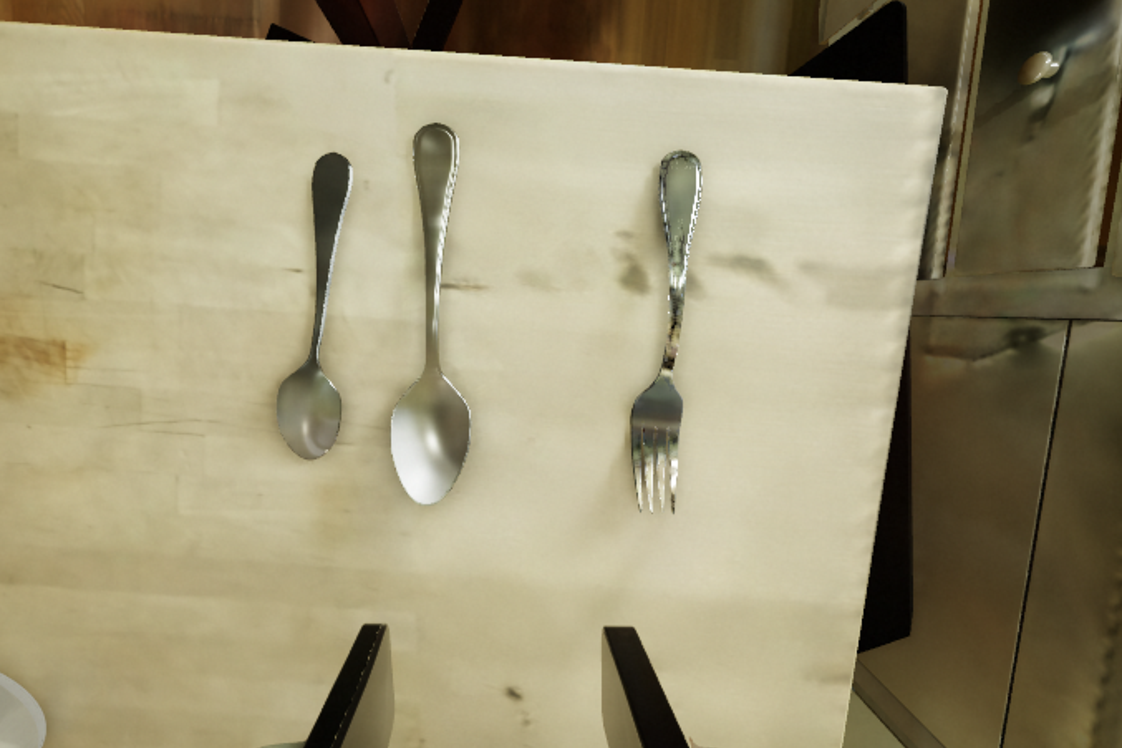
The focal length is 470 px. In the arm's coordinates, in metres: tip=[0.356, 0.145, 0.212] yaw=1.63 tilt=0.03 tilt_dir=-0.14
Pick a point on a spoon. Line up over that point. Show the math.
Spoon: at (304, 407)
Spot straight below the gripper: (502, 445)
Error right in the image: about -0.101 m
Error up in the image: about 0.024 m
Image right, in the arm's axes = (cos(yaw), sin(yaw)) = (cos(1.63), sin(1.63)) = (-0.059, 0.998)
Image up, in the arm's axes = (-sin(yaw), cos(yaw)) = (-0.998, -0.059)
Move = error right * image right + error up * image up = -0.101 * (-0.059, 0.998) + 0.024 * (-0.998, -0.059) = (-0.018, -0.102) m
New position = tip + move = (0.356, 0.145) + (-0.018, -0.102) = (0.338, 0.043) m
Length of the move = sqrt((-0.018)^2 + (-0.102)^2) = 0.104 m
Lined up already (within 0.02 m)? 0.104 >= 0.02, so no
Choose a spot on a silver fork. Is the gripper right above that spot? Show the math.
Silver fork: at (675, 168)
Spot straight below the gripper: (502, 445)
Error right in the image: about 0.088 m
Error up in the image: about 0.146 m
Image right, in the arm's axes = (cos(yaw), sin(yaw)) = (cos(1.63), sin(1.63)) = (-0.059, 0.998)
Image up, in the arm's axes = (-sin(yaw), cos(yaw)) = (-0.998, -0.059)
Move = error right * image right + error up * image up = 0.088 * (-0.059, 0.998) + 0.146 * (-0.998, -0.059) = (-0.151, 0.079) m
New position = tip + move = (0.356, 0.145) + (-0.151, 0.079) = (0.205, 0.224) m
Length of the move = sqrt((-0.151)^2 + 0.079^2) = 0.170 m
Lined up (within 0.02 m)? 0.170 >= 0.02, so no
